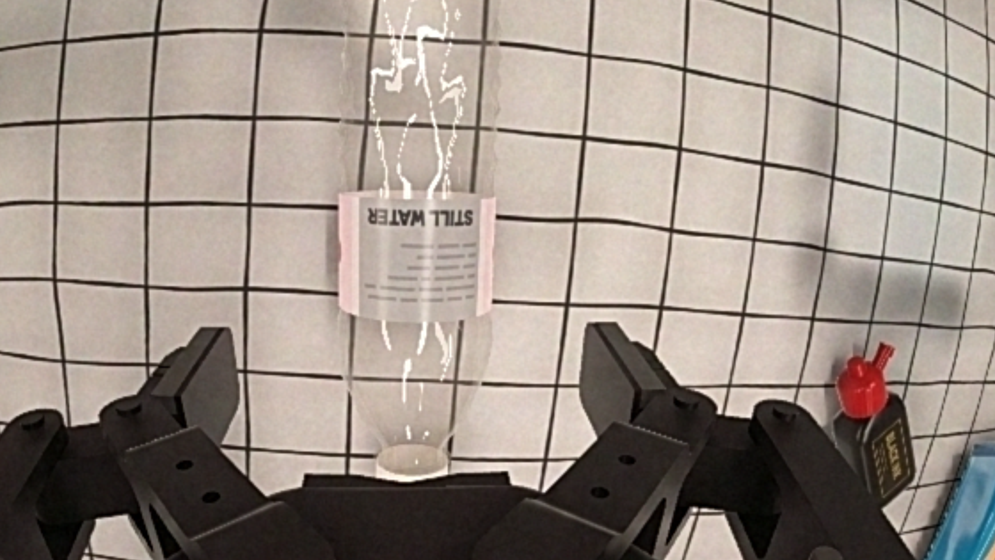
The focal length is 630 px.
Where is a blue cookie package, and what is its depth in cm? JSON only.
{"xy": [992, 525], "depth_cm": 30.0}
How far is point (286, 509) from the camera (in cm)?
7.0
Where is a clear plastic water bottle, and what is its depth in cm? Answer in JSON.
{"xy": [416, 8], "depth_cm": 19.3}
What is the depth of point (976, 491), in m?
0.310
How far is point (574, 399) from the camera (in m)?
0.295
